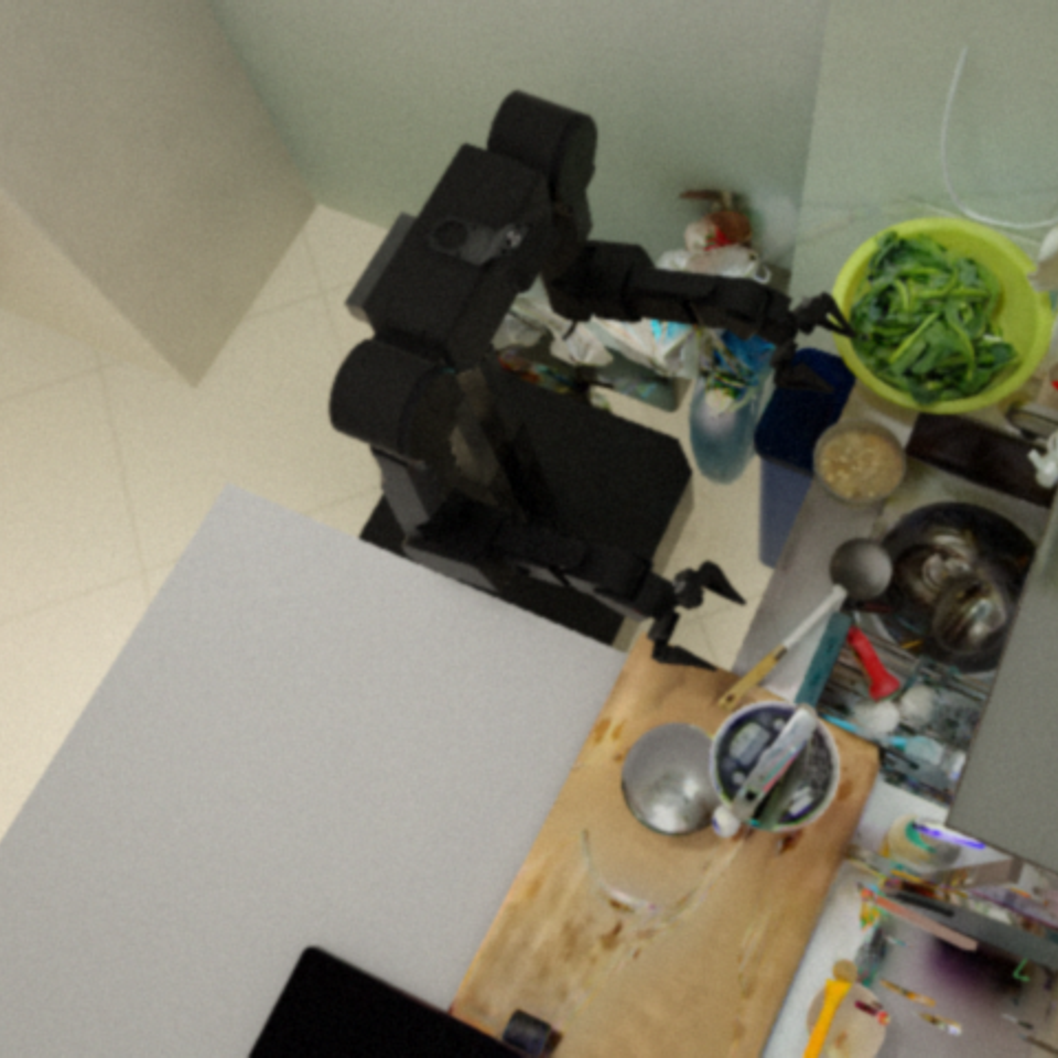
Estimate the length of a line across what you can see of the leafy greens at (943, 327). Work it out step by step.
Real size: about 25.1 cm
Endpoints: (872, 290), (1011, 363)
Apparent size = sqrt((1011 - 872)^2 + (363 - 290)^2) = 157 px
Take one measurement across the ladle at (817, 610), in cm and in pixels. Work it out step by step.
Real size: about 36.0 cm
Endpoints: (720, 708), (882, 546)
Apparent size = sqrt((882 - 720)^2 + (708 - 546)^2) = 229 px
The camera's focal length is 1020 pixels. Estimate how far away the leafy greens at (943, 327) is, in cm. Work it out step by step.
Distance = focal length * real size / apparent size = 1020 * 25.1 / 157 = 163.1 cm
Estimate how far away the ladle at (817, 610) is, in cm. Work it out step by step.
Distance = focal length * real size / apparent size = 1020 * 36.0 / 229 = 160.3 cm
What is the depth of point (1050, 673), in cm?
106.0
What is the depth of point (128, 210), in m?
2.194
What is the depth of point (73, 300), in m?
2.353
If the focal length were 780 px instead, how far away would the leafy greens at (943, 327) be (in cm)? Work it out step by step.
Distance = focal length * real size / apparent size = 780 * 25.1 / 157 = 124.7 cm
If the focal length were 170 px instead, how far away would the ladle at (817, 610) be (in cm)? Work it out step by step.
Distance = focal length * real size / apparent size = 170 * 36.0 / 229 = 26.7 cm
